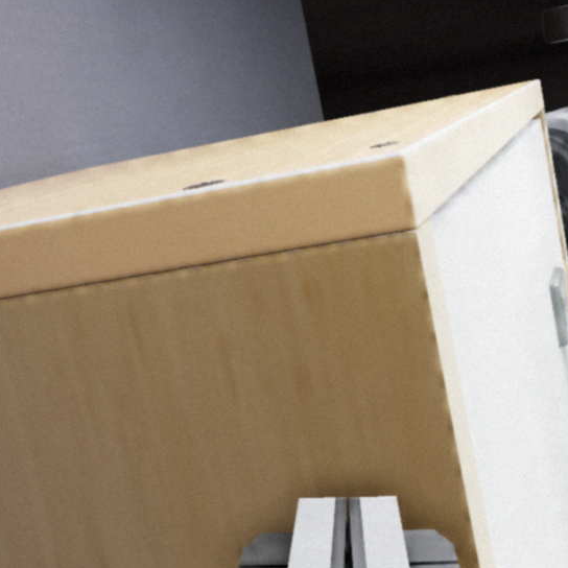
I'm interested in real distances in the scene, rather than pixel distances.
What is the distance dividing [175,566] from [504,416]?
76 millimetres

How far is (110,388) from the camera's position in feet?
0.60

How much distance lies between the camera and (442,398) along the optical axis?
6.56 inches

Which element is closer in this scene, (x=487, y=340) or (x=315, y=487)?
(x=315, y=487)

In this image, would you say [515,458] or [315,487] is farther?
[515,458]

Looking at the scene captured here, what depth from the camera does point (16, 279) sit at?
182mm

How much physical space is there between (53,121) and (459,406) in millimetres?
353

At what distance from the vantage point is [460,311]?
0.629 ft

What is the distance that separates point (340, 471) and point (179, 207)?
48mm

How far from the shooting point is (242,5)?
0.76 metres

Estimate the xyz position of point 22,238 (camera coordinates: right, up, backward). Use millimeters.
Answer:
(-41, 7, -181)

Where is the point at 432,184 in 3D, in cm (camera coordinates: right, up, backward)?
(2.4, 1.6, -17.9)

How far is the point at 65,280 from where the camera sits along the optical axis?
0.591 feet

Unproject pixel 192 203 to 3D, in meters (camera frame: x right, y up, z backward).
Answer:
(-0.014, 0.012, -0.171)

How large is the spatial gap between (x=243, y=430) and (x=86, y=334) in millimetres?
30

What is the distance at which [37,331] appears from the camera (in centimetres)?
18.3

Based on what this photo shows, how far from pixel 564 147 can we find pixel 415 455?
1.548ft

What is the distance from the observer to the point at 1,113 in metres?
0.45

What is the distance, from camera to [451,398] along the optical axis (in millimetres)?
169

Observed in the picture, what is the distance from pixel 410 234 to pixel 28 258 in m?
0.06
